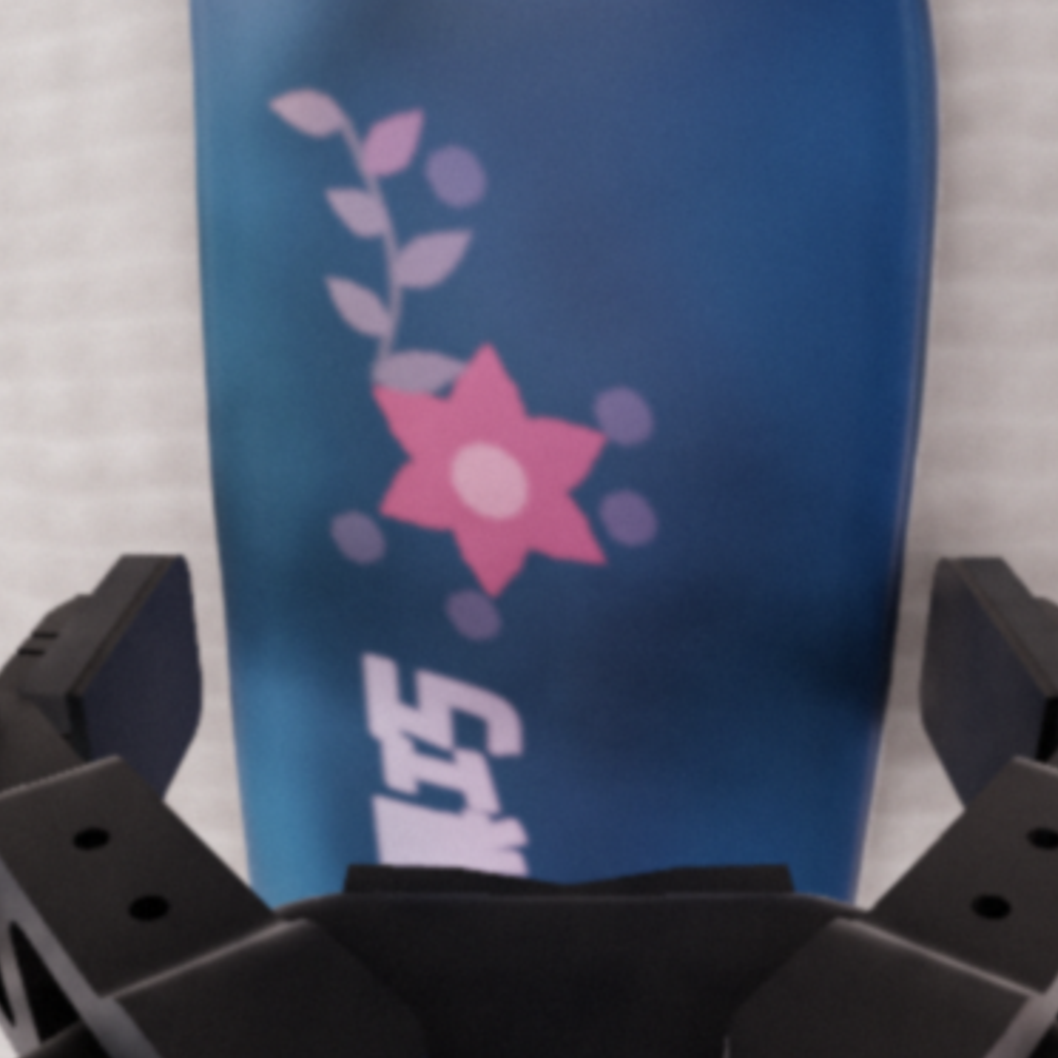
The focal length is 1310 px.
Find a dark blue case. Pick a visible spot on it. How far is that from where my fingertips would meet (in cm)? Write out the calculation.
Where the fingertips would meet: pixel (562, 613), depth ≈ 15.4 cm
Dark blue case: pixel (669, 570), depth ≈ 14.3 cm
Forward = object depth − fingertip depth = 14.3 − 15.4 = -1.1 cm
Right of the fingertips ≈ 1.2 cm
Down from the fingertips ≈ -0.6 cm
Straight-line distance = √(forward² + right² + down²) = √((-1.1)² + 1.2² + (-0.6)²) = 1.7 cm
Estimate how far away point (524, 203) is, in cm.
13.2
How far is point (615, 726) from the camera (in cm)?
15.0
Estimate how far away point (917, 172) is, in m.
0.12
